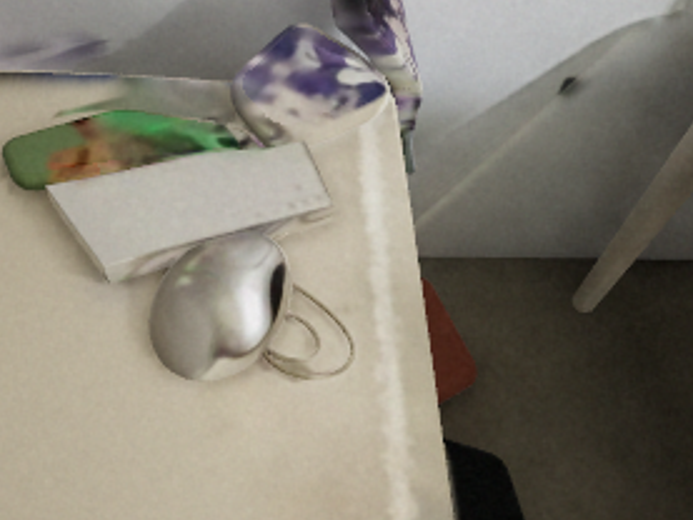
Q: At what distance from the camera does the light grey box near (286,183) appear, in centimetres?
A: 73.3 centimetres
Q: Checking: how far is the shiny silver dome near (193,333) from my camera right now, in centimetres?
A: 64.0 centimetres
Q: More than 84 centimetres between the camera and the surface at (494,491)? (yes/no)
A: Yes
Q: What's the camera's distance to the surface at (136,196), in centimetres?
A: 70.9 centimetres
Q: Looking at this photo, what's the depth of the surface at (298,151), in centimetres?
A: 75.6 centimetres
